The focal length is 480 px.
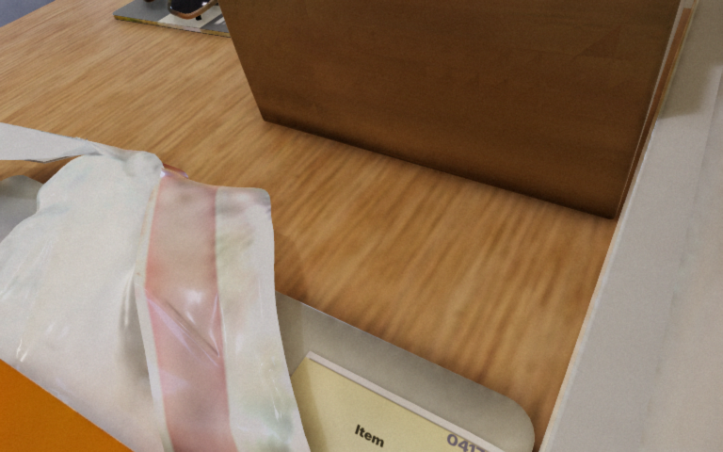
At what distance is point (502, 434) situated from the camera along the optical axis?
5.84 inches

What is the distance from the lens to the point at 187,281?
0.556 ft

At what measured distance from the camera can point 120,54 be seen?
0.412 metres

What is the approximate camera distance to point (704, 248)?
0.110 m

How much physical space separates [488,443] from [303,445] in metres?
0.058

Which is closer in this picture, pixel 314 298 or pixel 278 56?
pixel 314 298

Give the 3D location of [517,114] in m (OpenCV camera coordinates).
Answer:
(0.066, -0.047, 0.202)

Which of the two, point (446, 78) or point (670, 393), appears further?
point (446, 78)

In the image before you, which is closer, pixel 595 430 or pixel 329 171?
pixel 595 430

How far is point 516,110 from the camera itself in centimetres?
20.1

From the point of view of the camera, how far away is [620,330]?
0.123 metres

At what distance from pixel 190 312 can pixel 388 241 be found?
0.321 ft

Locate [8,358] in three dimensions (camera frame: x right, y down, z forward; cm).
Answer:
(-13.2, 4.9, 17.8)

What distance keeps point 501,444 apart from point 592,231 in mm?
112

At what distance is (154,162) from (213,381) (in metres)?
0.139

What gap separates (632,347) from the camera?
120 mm

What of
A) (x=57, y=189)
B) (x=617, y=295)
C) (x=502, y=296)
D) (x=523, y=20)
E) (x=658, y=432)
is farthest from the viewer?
(x=57, y=189)

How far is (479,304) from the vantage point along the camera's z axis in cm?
19.6

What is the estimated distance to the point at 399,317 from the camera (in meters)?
0.197

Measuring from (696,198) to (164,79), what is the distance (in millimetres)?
354

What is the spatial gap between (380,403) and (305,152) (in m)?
0.166

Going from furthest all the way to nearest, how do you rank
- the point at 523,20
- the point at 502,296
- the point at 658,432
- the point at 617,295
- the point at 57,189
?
the point at 57,189 → the point at 502,296 → the point at 523,20 → the point at 617,295 → the point at 658,432

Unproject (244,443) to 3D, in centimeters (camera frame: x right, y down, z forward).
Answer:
(-3.3, 6.2, 13.5)
